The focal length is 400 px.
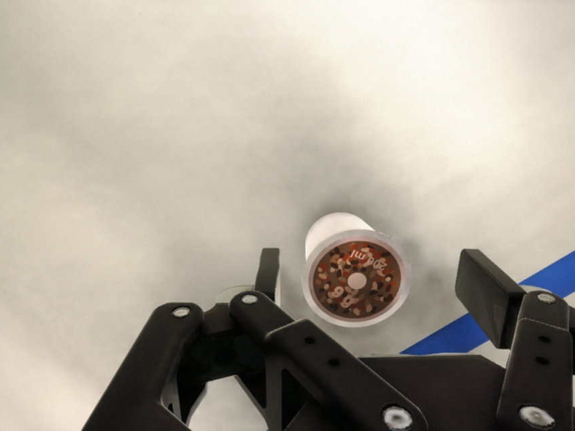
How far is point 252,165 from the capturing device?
19.7 cm

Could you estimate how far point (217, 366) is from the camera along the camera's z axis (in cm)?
11.3

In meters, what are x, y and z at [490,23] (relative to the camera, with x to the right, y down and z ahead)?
(0.092, -0.087, 0.175)

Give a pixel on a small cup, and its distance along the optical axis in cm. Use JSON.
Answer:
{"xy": [356, 285], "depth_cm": 16.5}

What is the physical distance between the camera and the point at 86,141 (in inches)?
7.68

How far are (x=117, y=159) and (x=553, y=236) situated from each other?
9.01 inches

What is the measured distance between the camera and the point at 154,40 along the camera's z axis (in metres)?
0.181

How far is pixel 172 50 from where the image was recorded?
0.182 metres

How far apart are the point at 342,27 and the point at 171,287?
15.7cm

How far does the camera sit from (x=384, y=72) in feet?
0.598

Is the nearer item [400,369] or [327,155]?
[400,369]

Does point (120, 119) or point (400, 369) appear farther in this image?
point (120, 119)

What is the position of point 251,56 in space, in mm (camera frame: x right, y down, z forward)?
(-16, -72, 182)

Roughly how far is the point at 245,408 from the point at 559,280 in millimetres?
197

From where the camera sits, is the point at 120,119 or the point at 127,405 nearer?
the point at 127,405

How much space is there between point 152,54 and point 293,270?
0.409 feet

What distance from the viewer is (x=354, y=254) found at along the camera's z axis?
6.32 inches

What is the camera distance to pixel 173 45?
18.1cm
